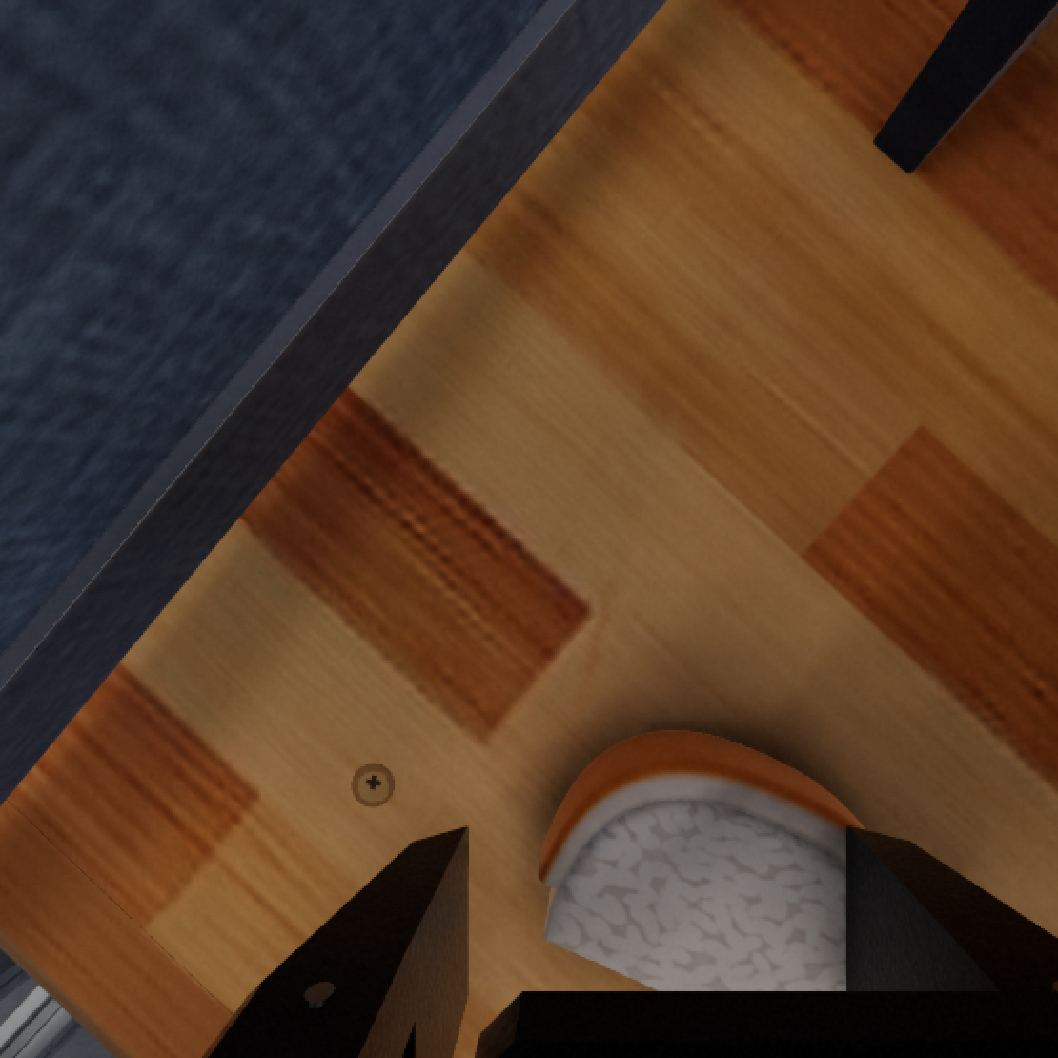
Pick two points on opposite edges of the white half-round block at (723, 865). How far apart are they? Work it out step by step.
Real size ≈ 4.6 cm
Edge pixels: (543, 845), (846, 880)
Apparent size = √((846 − 543)² + (880 − 845)²) = 305 px
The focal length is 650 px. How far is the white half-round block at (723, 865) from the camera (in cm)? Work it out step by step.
Depth = focal length × real size ÷ apparent size = 650 × 4.6 ÷ 305 = 9.8 cm
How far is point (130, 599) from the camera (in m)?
0.11
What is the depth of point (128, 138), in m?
0.06
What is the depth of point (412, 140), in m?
0.10
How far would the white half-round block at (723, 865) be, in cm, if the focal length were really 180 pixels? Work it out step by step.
Depth = focal length × real size ÷ apparent size = 180 × 4.6 ÷ 305 = 2.7 cm
